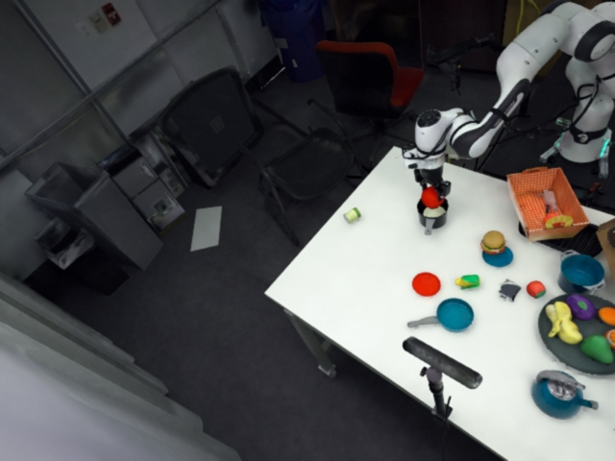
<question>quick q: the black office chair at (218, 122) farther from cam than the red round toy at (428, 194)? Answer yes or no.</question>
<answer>yes</answer>
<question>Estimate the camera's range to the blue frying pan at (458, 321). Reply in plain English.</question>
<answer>The depth is 1.31 metres.</answer>
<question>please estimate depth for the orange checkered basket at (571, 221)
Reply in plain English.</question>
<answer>1.27 metres from the camera.</answer>
